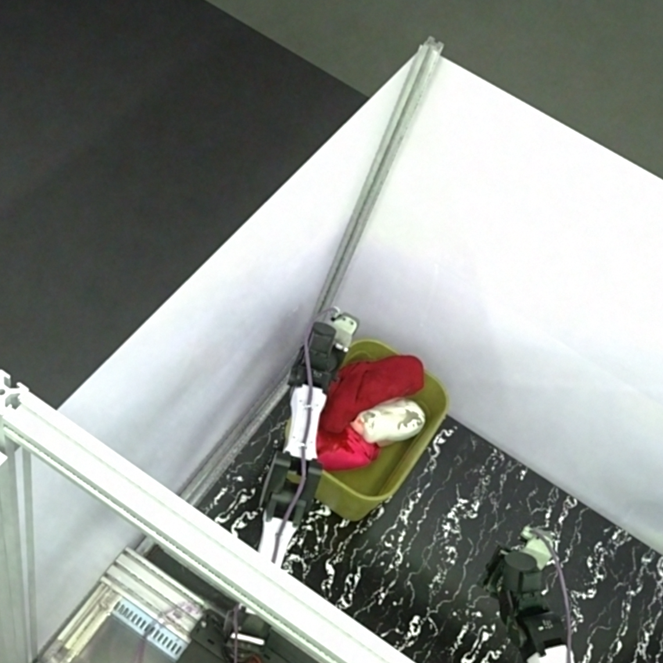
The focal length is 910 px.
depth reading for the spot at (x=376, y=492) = 212 centimetres
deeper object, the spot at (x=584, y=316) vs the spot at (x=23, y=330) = the spot at (x=23, y=330)
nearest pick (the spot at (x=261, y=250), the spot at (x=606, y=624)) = the spot at (x=261, y=250)
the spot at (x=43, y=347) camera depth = 298 centimetres
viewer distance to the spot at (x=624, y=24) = 330 centimetres
